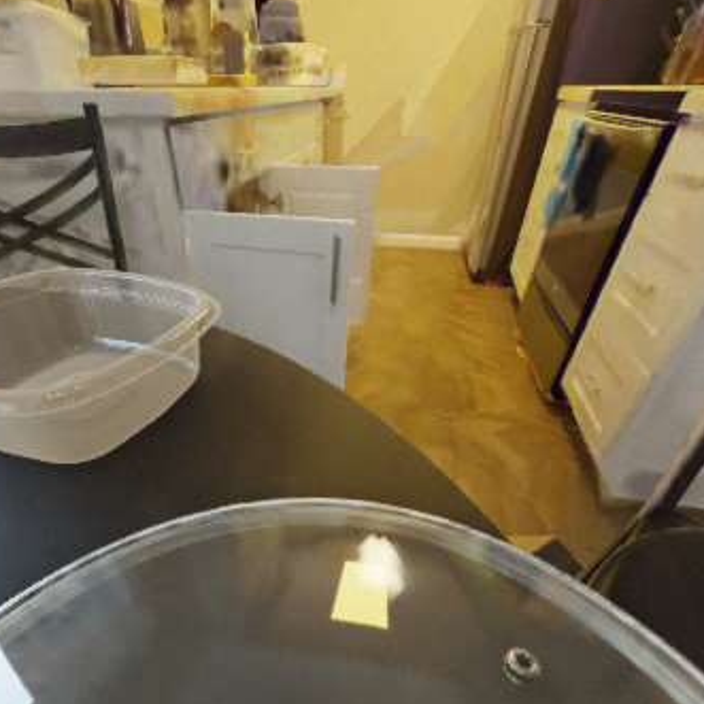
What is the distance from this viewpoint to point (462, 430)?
151.3 cm

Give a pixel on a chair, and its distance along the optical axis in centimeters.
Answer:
(60,139), 90.1 centimeters

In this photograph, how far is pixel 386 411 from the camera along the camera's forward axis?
1594 millimetres

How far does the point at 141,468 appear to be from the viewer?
0.692ft

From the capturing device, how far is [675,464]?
590mm

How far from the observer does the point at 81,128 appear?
0.891 metres

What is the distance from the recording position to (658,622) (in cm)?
41.3

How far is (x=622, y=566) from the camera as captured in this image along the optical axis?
0.484m

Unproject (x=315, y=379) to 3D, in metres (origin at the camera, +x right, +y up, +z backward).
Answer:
(-0.031, -0.041, -0.312)

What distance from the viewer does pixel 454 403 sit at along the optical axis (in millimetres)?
1680

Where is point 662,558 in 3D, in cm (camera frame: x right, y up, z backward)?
(38.2, -28.7, -49.6)
